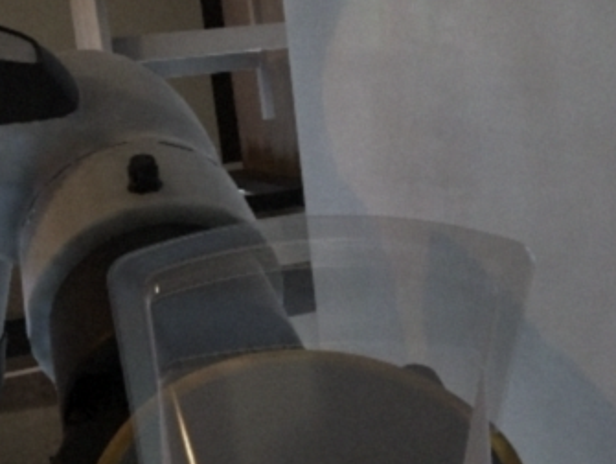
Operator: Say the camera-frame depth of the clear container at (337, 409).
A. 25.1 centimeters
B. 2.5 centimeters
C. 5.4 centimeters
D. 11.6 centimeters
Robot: D
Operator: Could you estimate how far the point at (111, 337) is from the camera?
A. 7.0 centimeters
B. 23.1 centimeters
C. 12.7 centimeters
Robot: B
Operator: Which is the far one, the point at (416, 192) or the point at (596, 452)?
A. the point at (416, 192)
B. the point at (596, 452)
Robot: A
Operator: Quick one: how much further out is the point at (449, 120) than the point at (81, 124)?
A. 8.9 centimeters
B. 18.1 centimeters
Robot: A
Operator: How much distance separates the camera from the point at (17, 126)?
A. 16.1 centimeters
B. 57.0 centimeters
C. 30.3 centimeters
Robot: C
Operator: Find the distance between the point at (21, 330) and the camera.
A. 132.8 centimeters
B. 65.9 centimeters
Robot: A
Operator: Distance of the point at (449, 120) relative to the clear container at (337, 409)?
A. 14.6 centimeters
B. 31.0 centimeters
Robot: B
